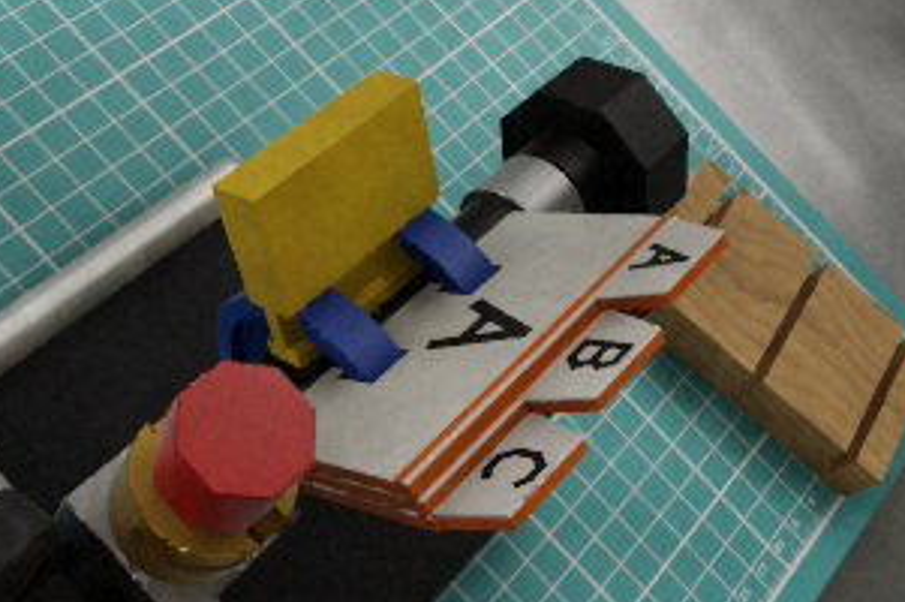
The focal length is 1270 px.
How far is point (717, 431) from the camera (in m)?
0.375
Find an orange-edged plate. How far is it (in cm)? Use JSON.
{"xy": [389, 428], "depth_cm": 19.4}
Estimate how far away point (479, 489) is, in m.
0.182
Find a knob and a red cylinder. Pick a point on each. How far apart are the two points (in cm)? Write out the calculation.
Knob: at (590, 97), depth ≈ 26.2 cm
Red cylinder: at (230, 449), depth ≈ 15.9 cm
Offset in the image plane ≈ 8.2 cm
Depth offset = 26.2 − 15.9 = 10.3 cm
Total distance = √(offset in the image plane² + depth offset²) = √(8.2² + 10.3²) = 13.2 cm
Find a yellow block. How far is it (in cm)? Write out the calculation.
Pixel: (374, 158)
Edges: (245, 285), (432, 154)
Apparent size = √((432 − 245)² + (285 − 154)²) = 228 px
Physical size ≈ 4.1 cm
Depth = focal length × physical size / apparent size = 1270 × 4.1 / 228 = 22.8 cm
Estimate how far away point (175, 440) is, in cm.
15.7
